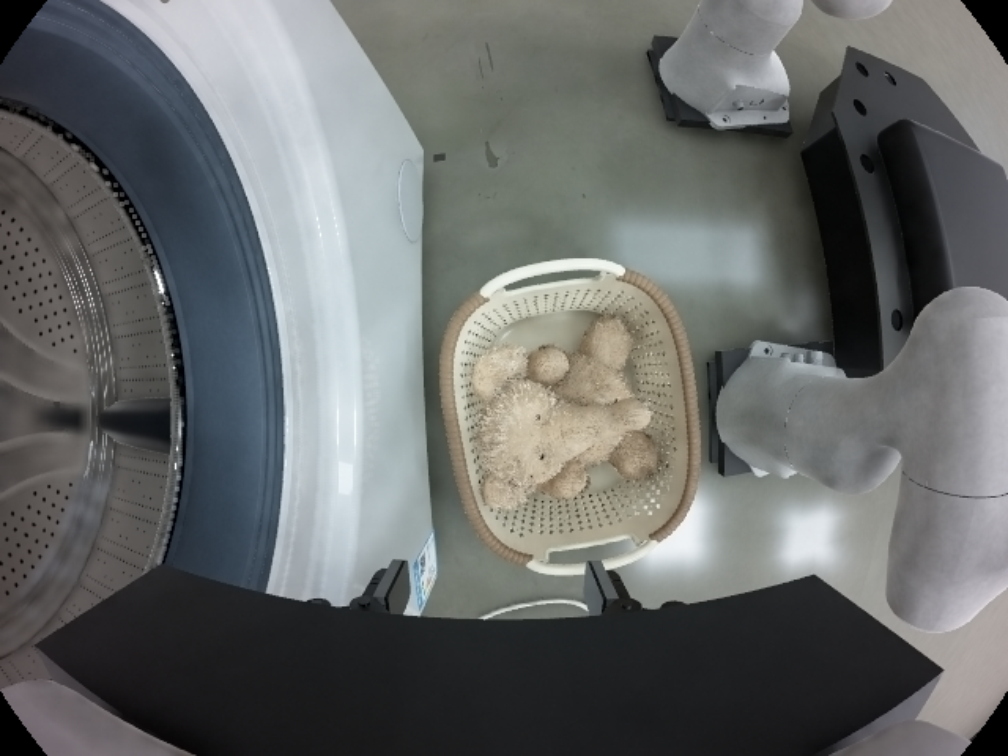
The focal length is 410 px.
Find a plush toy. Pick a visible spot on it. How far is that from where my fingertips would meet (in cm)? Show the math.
Where the fingertips would meet: at (496, 573), depth ≈ 18.5 cm
Plush toy: at (559, 421), depth ≈ 37.9 cm
Ahead = object depth - fingertip depth = 37.9 - 18.5 = 19.4 cm
Right of the fingertips ≈ 5.6 cm
Down from the fingertips ≈ -5.6 cm
Distance = √(ahead² + right² + down²) = √(19.4² + 5.6² + (-5.6)²) = 21.0 cm
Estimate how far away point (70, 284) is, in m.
0.281
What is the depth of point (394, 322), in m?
0.390
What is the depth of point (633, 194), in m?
0.502
